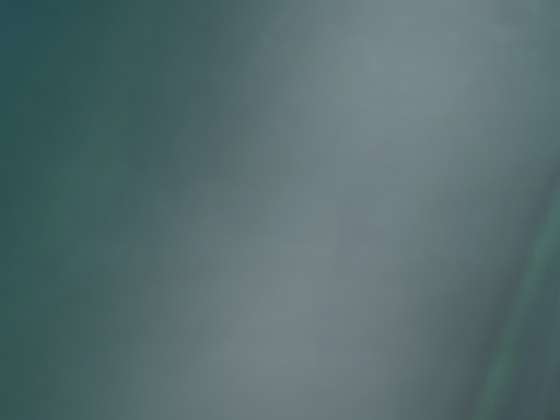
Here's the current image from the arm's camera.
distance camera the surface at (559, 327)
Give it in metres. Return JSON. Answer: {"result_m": 0.174}
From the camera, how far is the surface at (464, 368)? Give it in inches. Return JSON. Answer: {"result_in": 6.8}
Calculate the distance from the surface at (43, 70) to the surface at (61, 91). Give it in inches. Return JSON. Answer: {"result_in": 0.3}
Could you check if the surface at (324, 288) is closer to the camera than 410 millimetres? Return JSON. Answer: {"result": true}
